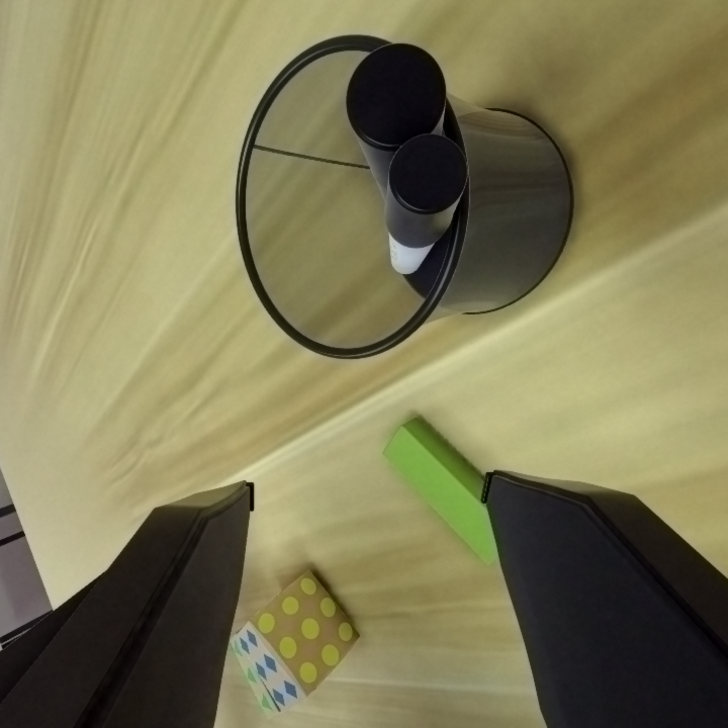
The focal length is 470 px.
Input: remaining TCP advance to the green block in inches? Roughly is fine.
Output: 5 inches
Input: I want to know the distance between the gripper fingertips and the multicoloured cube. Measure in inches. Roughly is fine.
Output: 10 inches
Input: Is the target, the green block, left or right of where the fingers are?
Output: right
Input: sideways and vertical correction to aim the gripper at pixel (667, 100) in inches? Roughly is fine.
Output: 4 inches to the right, 3 inches up
